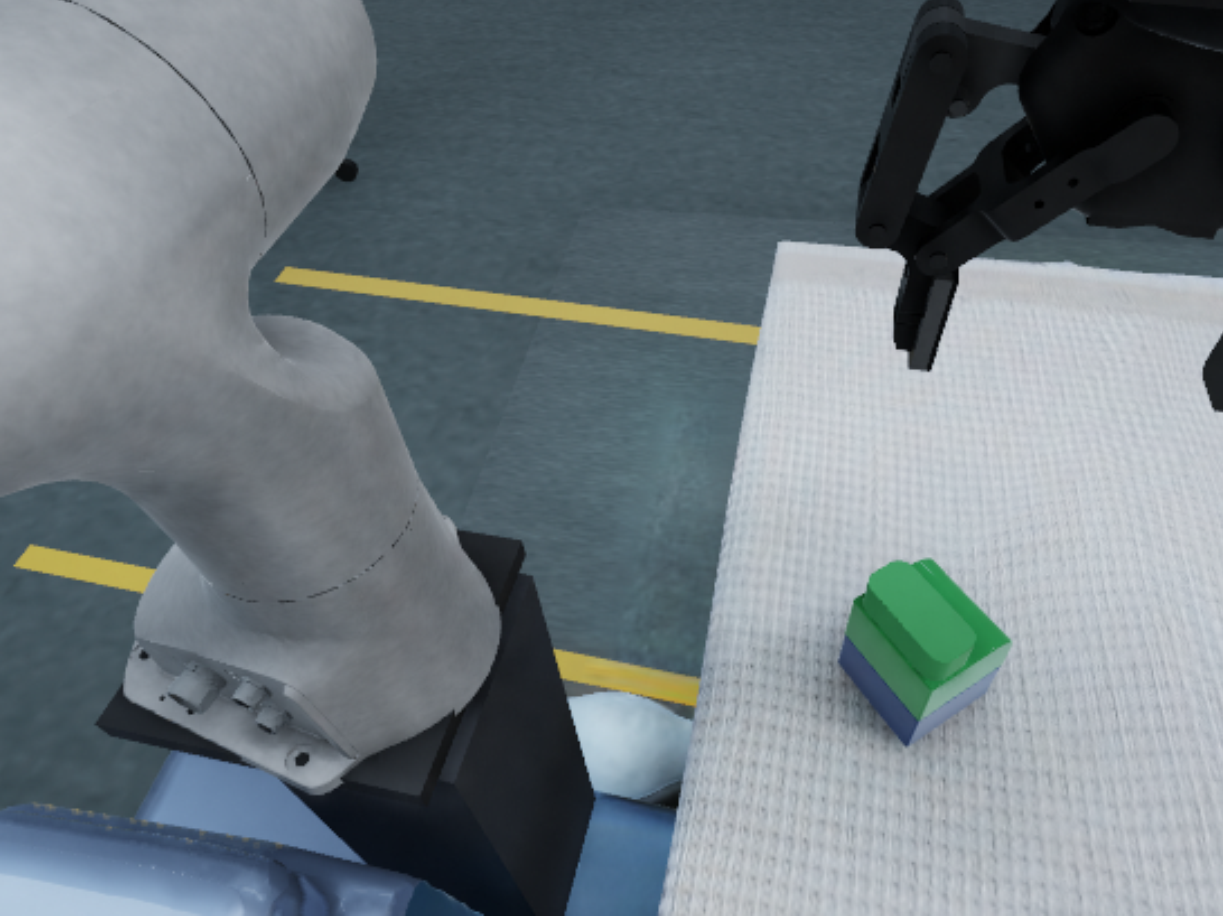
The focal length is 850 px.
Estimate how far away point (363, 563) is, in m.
0.397
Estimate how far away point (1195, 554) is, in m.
0.569
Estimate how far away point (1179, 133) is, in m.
0.201
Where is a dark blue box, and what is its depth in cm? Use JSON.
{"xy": [847, 652], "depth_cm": 50.4}
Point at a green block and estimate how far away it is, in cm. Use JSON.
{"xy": [901, 634], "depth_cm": 43.9}
